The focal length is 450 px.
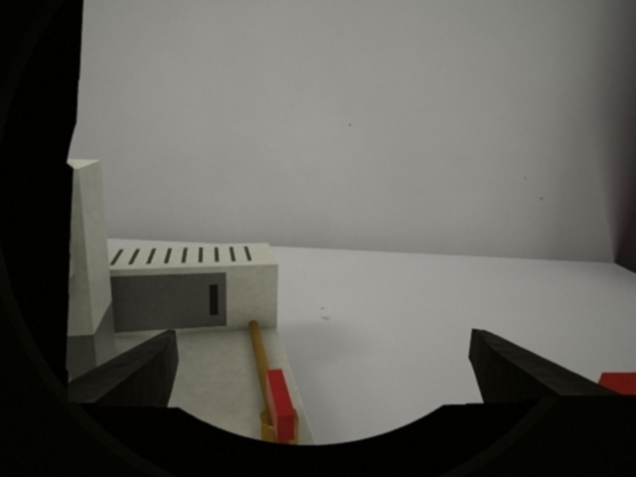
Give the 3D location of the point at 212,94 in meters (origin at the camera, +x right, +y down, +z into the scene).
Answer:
(-0.163, -0.221, 0.684)

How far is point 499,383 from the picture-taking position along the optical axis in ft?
0.373

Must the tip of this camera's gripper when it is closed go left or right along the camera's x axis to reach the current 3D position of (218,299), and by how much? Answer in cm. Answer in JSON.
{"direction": "left", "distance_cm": 7.5}

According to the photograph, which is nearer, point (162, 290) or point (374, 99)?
point (162, 290)

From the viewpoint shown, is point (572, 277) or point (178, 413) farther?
point (572, 277)

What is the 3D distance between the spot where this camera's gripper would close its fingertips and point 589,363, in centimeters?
37.6

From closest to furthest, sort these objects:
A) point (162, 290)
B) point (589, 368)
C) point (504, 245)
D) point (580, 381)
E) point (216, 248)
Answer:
1. point (580, 381)
2. point (162, 290)
3. point (216, 248)
4. point (589, 368)
5. point (504, 245)

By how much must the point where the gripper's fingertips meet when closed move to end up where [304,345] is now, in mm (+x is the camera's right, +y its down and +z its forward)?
(-15, 66, 283)

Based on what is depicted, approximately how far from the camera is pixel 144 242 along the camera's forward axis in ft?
2.380

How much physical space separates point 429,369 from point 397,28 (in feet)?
1.641

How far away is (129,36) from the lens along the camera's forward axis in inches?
26.22

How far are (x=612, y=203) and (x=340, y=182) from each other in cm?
43.1

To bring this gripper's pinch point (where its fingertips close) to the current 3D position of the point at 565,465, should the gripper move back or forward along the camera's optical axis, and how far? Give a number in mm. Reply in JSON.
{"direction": "back", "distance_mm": 117}

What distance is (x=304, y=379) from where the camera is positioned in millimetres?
360

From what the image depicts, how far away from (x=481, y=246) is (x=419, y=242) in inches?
3.97

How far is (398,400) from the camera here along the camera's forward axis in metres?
0.337

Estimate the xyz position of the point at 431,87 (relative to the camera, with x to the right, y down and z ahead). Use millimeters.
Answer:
(172, -227, 672)

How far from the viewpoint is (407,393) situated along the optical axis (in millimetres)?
348

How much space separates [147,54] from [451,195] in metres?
0.516

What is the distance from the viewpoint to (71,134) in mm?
15

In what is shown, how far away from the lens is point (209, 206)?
0.728 meters

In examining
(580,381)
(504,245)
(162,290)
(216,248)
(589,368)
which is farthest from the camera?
(504,245)

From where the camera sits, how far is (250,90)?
0.682 m

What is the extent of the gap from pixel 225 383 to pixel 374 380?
0.142m

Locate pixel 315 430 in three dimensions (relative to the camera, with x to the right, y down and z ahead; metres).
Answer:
(-0.002, 0.130, 0.300)

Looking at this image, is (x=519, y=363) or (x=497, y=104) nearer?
(x=519, y=363)

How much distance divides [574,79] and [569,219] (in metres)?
0.212
